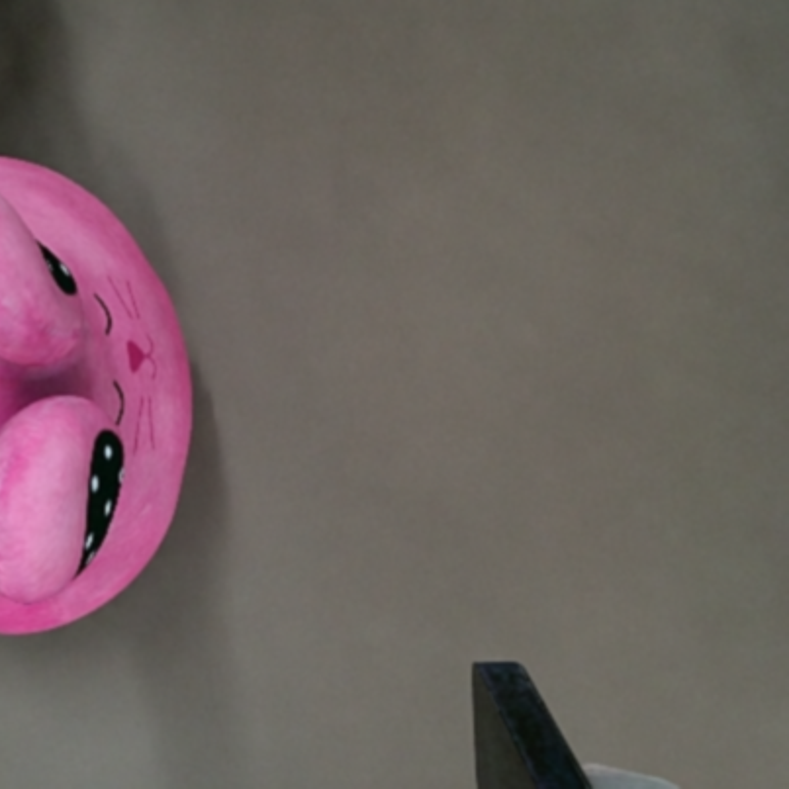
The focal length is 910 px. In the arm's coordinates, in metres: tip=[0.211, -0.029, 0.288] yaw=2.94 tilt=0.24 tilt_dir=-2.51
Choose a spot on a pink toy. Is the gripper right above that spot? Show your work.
Pink toy: pixel (20, 488)
Spot straight below the gripper: (164, 535)
Gap right in the image ≈ -0.042 m
Gap up in the image ≈ 0.031 m
Image right, in the arm's axes = (cos(yaw), sin(yaw)) = (cos(2.94), sin(2.94)) = (-0.980, 0.200)
Image up, in the arm's axes = (-sin(yaw), cos(yaw)) = (-0.200, -0.980)
Move = gap right × image right + gap up × image up = -0.042 × (-0.980, 0.200) + 0.031 × (-0.200, -0.980) = (0.035, -0.039) m
Target = tip + move = (0.211, -0.029) + (0.035, -0.039) = (0.246, -0.068) m
Length of the move = √(0.035² + (-0.039)²) = 0.052 m
Lined up (within 0.02 m)? 0.052 ≥ 0.02, so no
